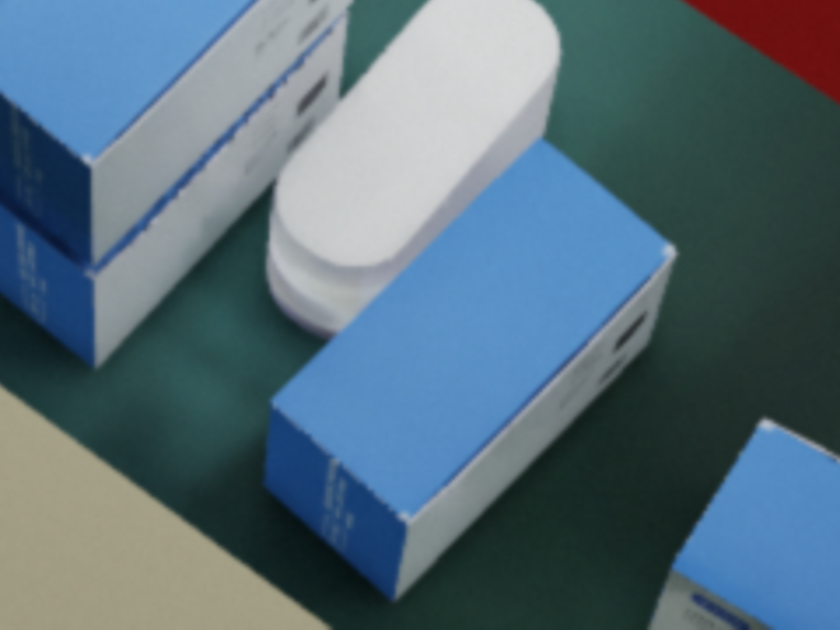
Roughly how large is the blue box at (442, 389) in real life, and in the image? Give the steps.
Physical size ≈ 20.6 cm
Opposite edges: (308, 524), (626, 206)
Size in pixels = √((626 - 308)² + (524 - 206)²) = 450 px
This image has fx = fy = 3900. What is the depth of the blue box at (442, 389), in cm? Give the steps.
Depth = focal length × physical size / size in pixels = 3900 × 20.6 / 450 = 178.5 cm
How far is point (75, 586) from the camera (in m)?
1.383
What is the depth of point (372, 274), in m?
1.772
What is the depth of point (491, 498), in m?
1.801
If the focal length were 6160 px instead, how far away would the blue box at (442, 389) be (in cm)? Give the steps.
Depth = focal length × physical size / size in pixels = 6160 × 20.6 / 450 = 282.0 cm
